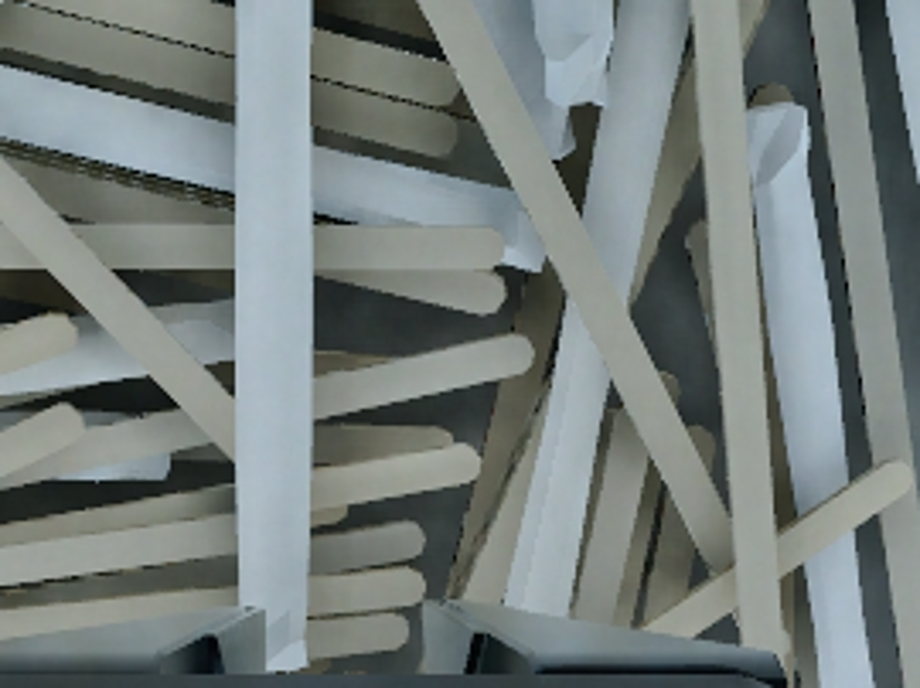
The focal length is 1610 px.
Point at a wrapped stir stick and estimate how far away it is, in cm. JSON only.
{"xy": [267, 229], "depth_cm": 20.6}
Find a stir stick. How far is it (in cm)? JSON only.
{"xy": [758, 621], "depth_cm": 23.1}
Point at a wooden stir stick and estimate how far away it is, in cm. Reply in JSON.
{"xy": [574, 263], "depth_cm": 21.2}
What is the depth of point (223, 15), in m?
0.207
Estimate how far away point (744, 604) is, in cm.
23.0
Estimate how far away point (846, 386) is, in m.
0.232
